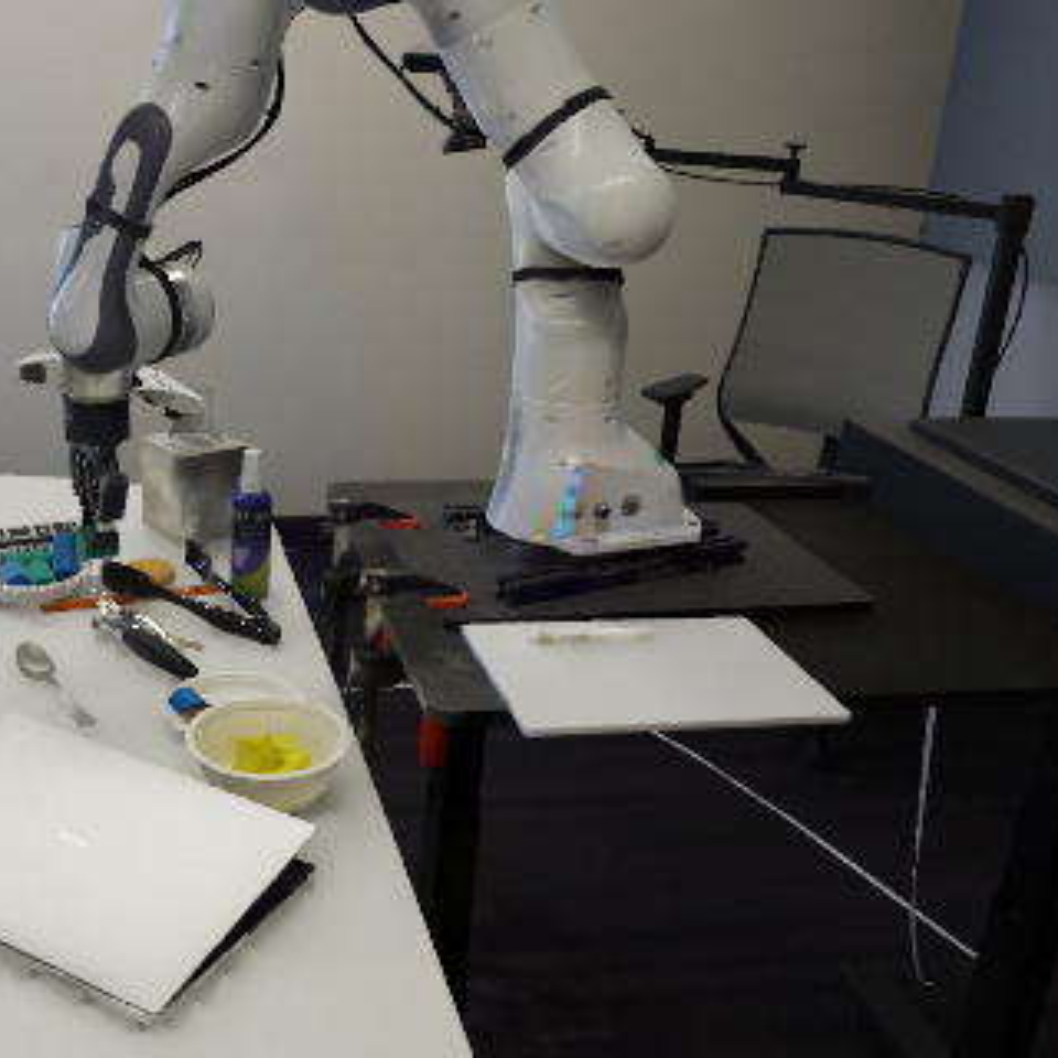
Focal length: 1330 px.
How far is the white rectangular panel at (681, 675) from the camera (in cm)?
123.8
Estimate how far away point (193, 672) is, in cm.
145.7
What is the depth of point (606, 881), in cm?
241.7
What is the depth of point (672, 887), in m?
2.408
